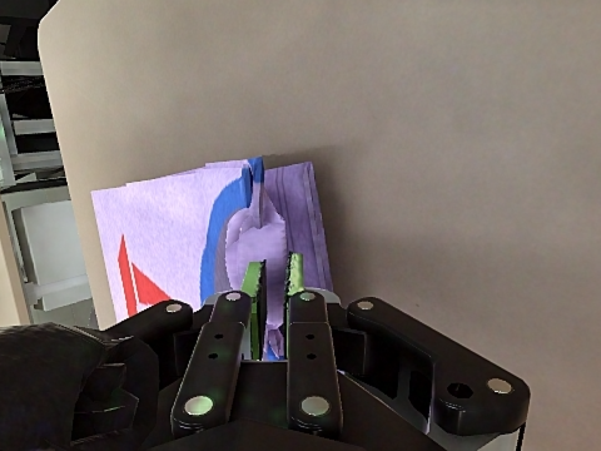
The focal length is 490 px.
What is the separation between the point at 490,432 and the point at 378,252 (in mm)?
120

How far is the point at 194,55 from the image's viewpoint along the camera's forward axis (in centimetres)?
29.9

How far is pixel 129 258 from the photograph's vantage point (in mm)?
331

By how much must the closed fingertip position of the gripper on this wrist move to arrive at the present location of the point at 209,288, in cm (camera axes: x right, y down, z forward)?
(-3.9, 1.3, 5.8)

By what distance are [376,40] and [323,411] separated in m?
0.16

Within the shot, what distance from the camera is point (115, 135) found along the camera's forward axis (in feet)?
1.29

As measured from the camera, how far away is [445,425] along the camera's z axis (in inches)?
4.50

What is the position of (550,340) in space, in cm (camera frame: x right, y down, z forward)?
(9.1, 4.2, 18.1)

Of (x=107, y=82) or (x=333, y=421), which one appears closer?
(x=333, y=421)

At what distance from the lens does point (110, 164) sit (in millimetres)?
409

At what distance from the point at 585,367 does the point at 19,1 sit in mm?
1458

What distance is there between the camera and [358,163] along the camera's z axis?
227mm

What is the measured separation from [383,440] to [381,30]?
0.16 m

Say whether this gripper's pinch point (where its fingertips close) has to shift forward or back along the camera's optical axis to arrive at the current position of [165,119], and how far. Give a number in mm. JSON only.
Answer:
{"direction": "forward", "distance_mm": 129}

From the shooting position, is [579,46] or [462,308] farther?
[462,308]

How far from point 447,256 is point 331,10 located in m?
0.12

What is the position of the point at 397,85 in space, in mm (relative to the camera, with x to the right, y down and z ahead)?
(40, -58, 205)

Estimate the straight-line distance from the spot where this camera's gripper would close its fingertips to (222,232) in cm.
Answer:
4.2

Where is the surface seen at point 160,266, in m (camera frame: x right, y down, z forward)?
(-0.085, 0.025, 0.297)

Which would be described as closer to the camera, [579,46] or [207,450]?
[207,450]

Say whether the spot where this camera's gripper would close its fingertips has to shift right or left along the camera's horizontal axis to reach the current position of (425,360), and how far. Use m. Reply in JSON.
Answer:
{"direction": "right", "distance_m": 0.044}

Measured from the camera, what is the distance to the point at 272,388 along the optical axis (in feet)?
0.40

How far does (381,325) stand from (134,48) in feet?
0.95

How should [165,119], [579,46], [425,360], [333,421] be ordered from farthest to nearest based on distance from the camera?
[165,119], [579,46], [425,360], [333,421]

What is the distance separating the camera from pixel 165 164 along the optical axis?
1.138 feet

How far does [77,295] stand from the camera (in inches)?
54.35

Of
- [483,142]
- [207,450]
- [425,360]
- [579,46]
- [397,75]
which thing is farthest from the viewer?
[397,75]
